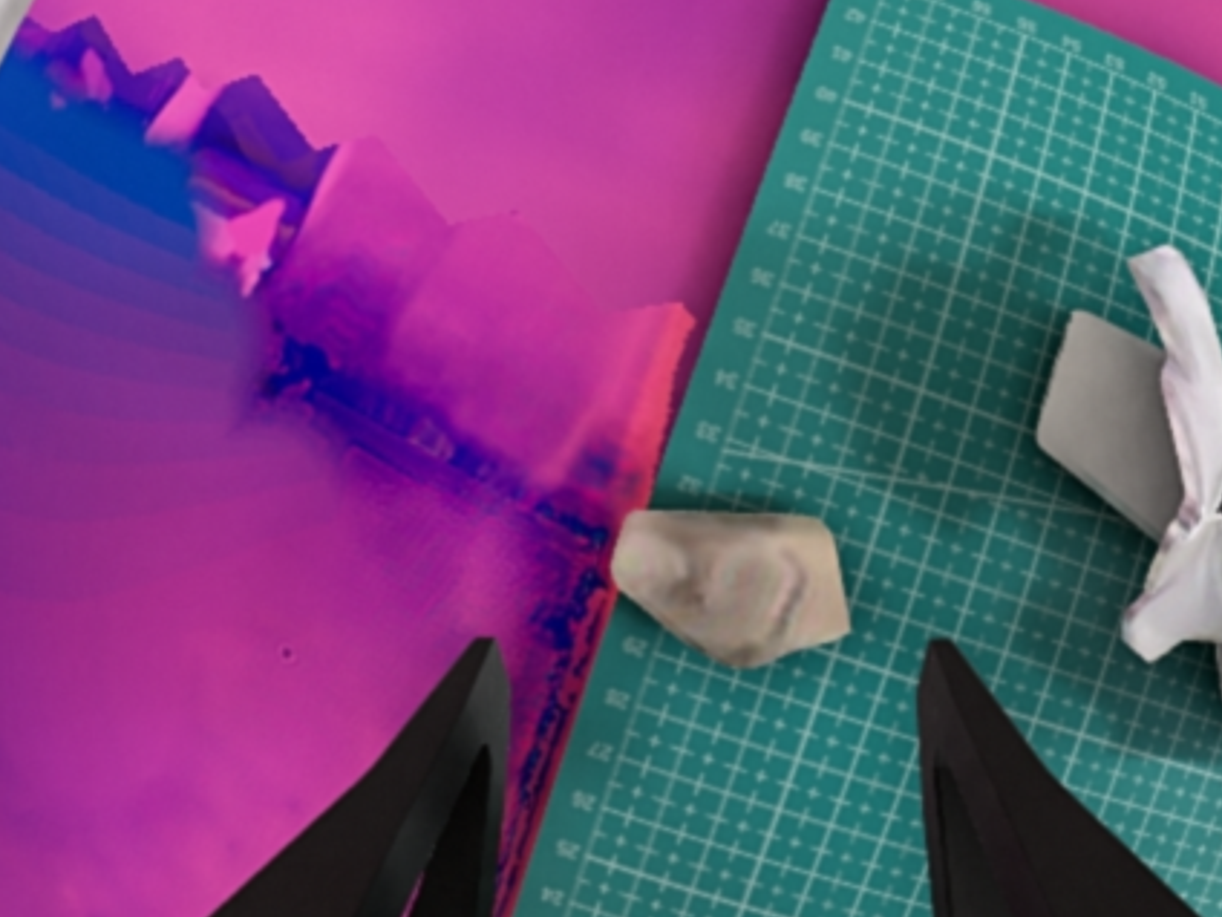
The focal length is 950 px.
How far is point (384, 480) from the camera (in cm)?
17.4
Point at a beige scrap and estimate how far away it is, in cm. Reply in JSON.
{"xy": [721, 563], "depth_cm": 15.8}
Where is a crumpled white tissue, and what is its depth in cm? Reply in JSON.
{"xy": [1197, 454], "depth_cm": 13.3}
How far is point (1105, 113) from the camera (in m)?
0.171
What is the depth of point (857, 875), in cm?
16.6
